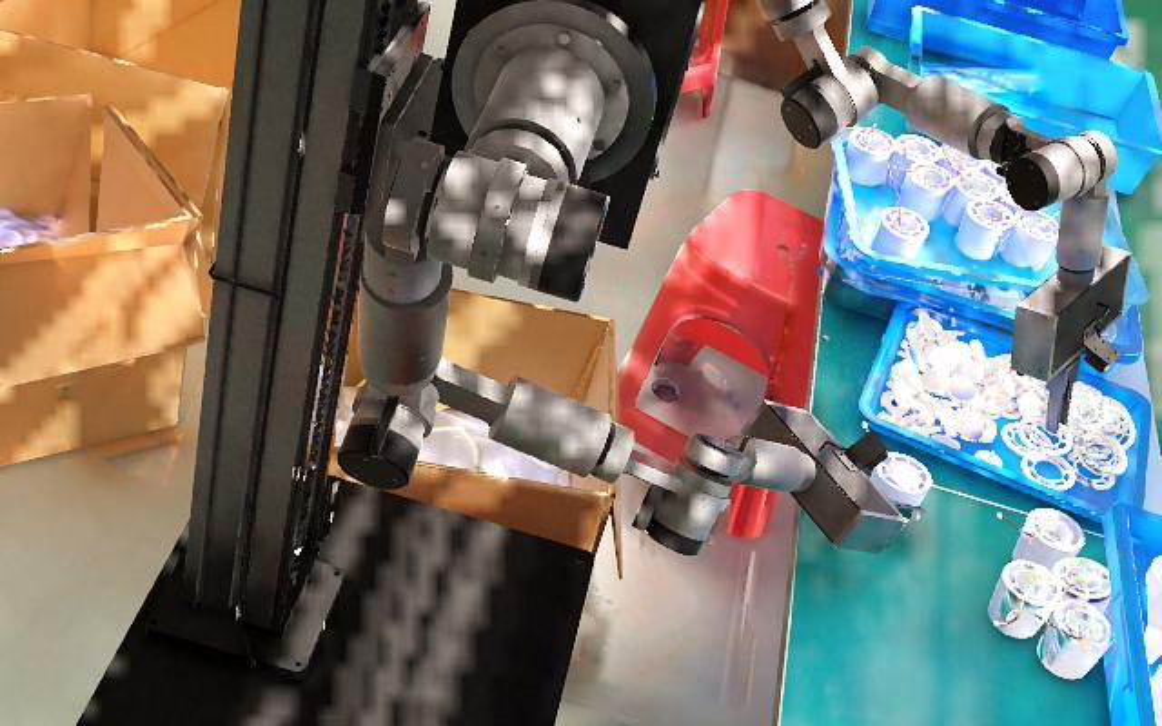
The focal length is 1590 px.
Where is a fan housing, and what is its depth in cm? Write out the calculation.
Pixel: (1079, 627)
Edge pixels: (1064, 600), (1085, 675)
Size in the image = √((1085 - 1064)² + (675 - 600)²) = 78 px
Actual size ≈ 7.2 cm
Distance from the camera = focal length · actual size / size in the image = 1590 · 7.2 / 78 = 146.8 cm
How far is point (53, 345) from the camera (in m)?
2.169
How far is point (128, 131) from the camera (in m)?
2.410
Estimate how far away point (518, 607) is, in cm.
197.5
